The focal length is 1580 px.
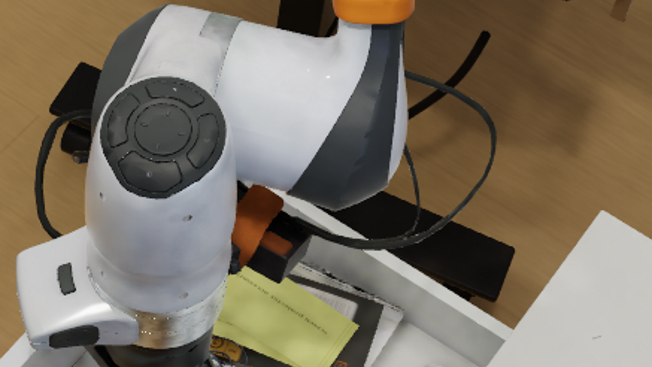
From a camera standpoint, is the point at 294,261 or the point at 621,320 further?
the point at 621,320

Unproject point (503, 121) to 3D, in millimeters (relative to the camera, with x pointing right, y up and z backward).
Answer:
(250, 87, -2228)

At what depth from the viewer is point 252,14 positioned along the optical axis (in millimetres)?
2283

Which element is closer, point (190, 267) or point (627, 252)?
point (190, 267)

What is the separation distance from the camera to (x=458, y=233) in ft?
6.524

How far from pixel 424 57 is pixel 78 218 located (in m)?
0.563

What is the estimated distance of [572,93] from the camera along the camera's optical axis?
2.271 meters

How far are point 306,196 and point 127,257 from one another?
0.397 ft

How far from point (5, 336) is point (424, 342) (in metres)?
0.792

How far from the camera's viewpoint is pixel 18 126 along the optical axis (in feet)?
6.973

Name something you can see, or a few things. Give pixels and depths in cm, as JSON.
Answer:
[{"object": "flat rectangular slab", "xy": [387, 330], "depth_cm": 130.8}]

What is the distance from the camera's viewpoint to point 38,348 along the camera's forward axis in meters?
0.964

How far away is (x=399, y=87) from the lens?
0.936 meters

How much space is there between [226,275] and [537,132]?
1.317 meters

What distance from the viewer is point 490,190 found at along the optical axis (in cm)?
215.9

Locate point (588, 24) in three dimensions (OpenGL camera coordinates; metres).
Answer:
(0.390, 0.236, -2.349)

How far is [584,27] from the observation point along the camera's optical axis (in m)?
2.344

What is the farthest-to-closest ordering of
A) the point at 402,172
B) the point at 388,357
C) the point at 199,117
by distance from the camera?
1. the point at 402,172
2. the point at 388,357
3. the point at 199,117
